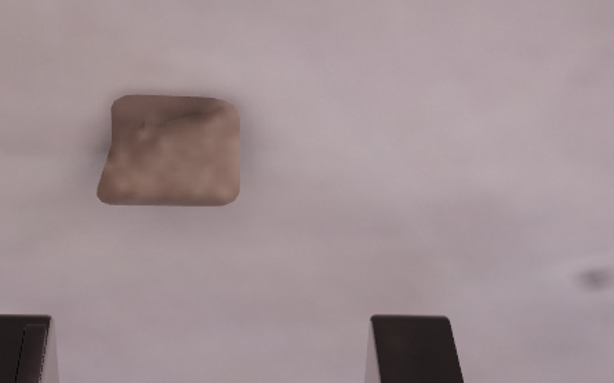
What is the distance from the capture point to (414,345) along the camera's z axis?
0.110m

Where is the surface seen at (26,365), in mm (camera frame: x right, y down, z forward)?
(-22, 14, 105)

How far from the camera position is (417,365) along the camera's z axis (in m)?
0.108

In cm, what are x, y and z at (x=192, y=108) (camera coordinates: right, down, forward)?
(-1.2, -0.9, 13.8)

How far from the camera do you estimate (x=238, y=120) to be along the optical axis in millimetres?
140

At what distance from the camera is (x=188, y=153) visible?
14.0 cm

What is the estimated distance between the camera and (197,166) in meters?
0.140

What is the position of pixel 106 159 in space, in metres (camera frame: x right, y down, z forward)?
(-0.022, -0.004, 0.144)

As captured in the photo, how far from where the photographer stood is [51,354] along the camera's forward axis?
0.110m

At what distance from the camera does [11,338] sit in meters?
0.108

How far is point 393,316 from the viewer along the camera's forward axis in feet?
0.370

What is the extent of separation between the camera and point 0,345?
107 millimetres
